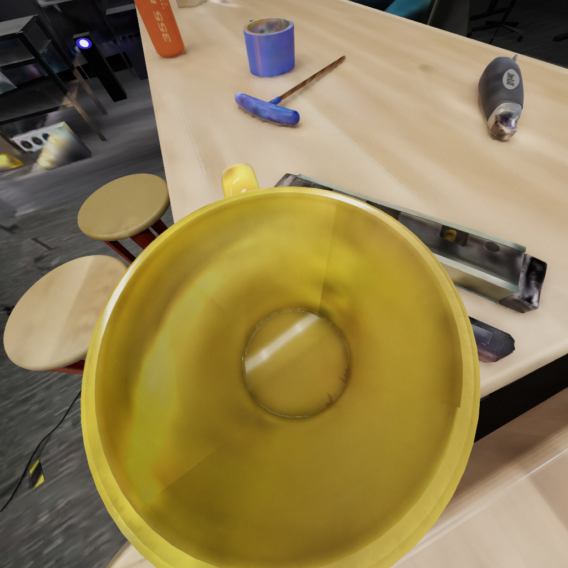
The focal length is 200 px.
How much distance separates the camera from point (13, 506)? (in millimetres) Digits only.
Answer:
877
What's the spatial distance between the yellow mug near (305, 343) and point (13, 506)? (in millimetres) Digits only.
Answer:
1704
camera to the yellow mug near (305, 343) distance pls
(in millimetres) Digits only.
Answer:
138
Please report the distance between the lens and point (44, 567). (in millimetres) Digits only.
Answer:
786
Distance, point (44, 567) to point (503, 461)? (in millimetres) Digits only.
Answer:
1625
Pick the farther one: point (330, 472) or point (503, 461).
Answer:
point (503, 461)
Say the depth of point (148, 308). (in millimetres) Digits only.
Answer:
61
